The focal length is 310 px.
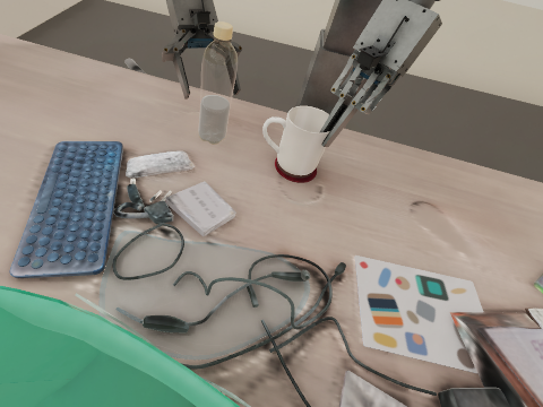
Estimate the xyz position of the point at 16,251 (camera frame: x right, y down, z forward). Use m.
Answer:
(-0.347, 0.065, 0.388)

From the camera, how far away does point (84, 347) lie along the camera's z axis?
0.308 metres

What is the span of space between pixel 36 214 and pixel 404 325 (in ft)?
1.848

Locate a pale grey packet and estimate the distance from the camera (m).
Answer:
(164, 161), 0.561 m

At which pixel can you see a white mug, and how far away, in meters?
(299, 123), 0.616 meters

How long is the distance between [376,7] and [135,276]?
0.700m

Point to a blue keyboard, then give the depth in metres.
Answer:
(78, 239), 0.418 metres

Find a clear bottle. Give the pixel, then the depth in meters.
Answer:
[220,68], 0.508 meters

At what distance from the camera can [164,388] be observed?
0.341 meters

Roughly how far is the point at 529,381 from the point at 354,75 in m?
0.468

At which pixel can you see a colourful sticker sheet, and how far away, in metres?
(415, 299), 0.507 metres

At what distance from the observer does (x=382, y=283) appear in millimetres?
511

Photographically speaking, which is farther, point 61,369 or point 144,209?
point 144,209

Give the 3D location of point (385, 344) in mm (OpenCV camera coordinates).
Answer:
(152, 192, 445)

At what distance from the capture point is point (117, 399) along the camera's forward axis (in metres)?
0.323

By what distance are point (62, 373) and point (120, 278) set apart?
12.4 cm

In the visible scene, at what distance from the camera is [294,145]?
56.3 cm

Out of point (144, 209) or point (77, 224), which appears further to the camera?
point (144, 209)

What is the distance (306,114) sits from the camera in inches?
23.78

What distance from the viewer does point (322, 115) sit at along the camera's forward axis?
59.6cm

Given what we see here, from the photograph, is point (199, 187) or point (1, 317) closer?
point (1, 317)

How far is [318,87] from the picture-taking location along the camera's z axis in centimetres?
80.4
